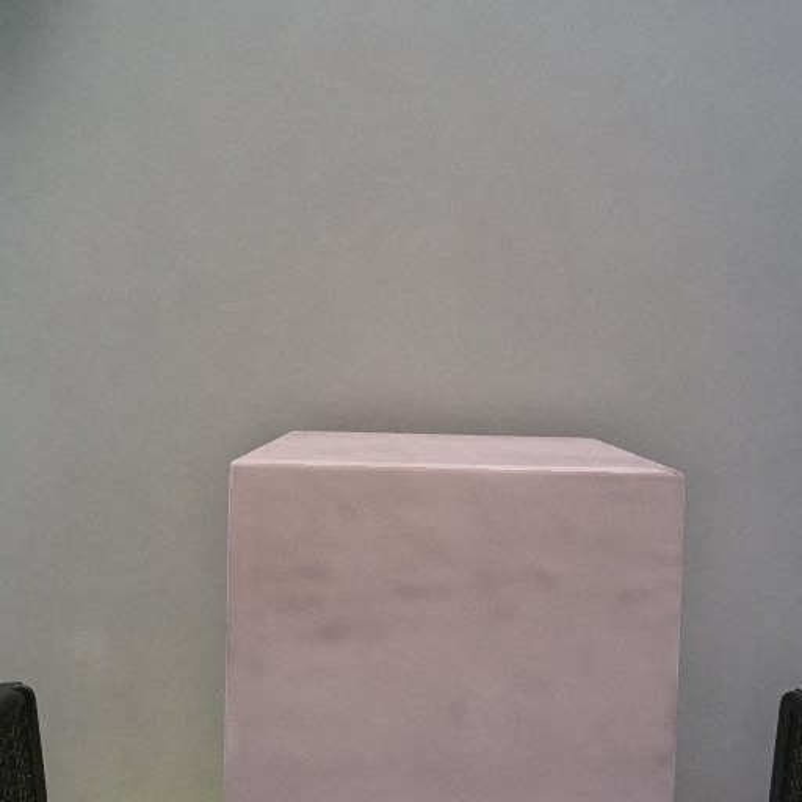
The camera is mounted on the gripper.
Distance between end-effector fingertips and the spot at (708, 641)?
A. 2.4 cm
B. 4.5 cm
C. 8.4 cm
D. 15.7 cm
C
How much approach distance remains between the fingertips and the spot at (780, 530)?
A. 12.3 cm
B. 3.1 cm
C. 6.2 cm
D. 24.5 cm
C
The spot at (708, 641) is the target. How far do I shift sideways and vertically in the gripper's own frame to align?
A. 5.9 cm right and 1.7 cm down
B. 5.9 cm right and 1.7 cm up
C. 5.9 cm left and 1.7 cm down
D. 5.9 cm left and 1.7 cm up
A
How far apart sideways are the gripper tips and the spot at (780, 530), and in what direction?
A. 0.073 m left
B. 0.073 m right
B
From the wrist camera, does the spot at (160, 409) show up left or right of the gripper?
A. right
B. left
B
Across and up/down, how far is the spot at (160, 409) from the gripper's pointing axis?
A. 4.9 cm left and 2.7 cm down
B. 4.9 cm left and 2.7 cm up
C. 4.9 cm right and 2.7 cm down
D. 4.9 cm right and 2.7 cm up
B
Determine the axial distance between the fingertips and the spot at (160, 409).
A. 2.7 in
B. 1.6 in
A
